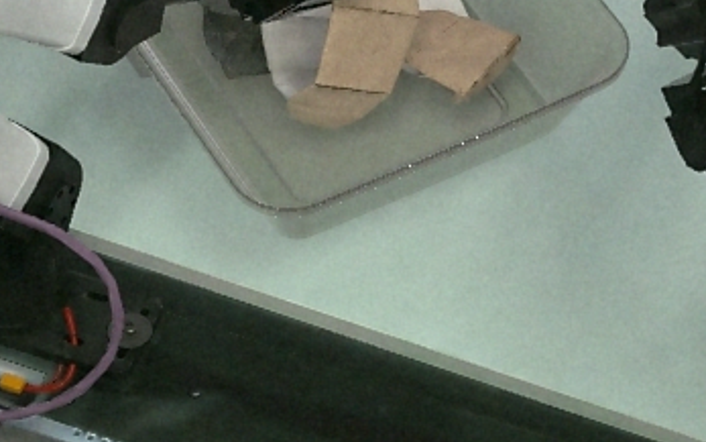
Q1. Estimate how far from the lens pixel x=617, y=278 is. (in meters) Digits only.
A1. 2.04

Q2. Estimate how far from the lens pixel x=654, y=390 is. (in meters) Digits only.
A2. 1.98

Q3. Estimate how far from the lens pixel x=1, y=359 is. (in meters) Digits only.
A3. 1.98

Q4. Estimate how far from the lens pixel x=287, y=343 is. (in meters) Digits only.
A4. 2.02

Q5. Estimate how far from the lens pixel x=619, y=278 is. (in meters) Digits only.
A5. 2.04

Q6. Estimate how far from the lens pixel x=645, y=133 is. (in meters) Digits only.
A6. 2.12

